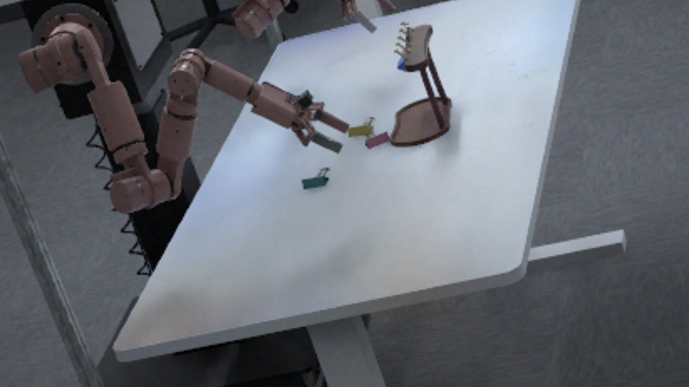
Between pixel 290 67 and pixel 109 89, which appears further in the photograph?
pixel 290 67

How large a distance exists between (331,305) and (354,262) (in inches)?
6.55

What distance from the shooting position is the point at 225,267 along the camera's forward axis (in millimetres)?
4025

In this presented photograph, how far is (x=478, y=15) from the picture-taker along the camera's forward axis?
16.213ft

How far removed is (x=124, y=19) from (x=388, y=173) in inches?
25.77

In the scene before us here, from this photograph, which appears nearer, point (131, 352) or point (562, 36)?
point (131, 352)

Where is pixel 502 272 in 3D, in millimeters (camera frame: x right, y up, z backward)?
(279, -139, -3615)

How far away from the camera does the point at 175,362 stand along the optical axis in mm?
4626

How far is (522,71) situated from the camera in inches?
177.28

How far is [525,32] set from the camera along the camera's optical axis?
15.506ft

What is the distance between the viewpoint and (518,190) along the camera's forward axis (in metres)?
3.919

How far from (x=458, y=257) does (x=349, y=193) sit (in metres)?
0.498

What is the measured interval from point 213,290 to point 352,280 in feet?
1.023

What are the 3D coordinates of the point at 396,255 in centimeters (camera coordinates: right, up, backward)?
(9.7, -11.6, -382.2)

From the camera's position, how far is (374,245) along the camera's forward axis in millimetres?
3895

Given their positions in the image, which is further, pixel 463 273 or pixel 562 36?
pixel 562 36

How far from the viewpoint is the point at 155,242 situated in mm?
4559
